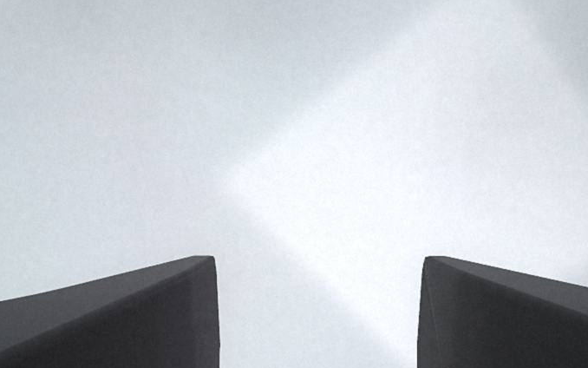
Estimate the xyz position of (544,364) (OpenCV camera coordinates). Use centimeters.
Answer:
(1.5, 1.1, 4.0)

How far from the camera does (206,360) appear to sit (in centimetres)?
6.9

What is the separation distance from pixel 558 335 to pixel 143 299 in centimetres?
2.6

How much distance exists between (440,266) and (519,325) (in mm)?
22

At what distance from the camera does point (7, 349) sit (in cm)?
2.7

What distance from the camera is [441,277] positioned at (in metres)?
0.065

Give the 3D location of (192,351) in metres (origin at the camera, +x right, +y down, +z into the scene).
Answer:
(-0.009, 0.015, 0.060)

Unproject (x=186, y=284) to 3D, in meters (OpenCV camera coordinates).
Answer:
(-0.009, 0.009, 0.058)

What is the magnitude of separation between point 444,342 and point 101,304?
0.120 ft

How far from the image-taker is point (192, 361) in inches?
2.37

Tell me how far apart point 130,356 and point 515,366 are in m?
0.025

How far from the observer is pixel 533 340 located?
0.042 m

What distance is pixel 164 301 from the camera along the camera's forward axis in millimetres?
50

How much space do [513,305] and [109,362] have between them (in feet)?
0.086

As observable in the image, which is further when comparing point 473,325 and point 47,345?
point 473,325

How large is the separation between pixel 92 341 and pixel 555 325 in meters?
0.026

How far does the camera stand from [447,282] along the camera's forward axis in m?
0.063

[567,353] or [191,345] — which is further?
[191,345]

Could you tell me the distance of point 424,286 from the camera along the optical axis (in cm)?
7.5

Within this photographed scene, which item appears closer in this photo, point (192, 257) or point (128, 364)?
point (128, 364)

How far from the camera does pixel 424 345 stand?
0.075m
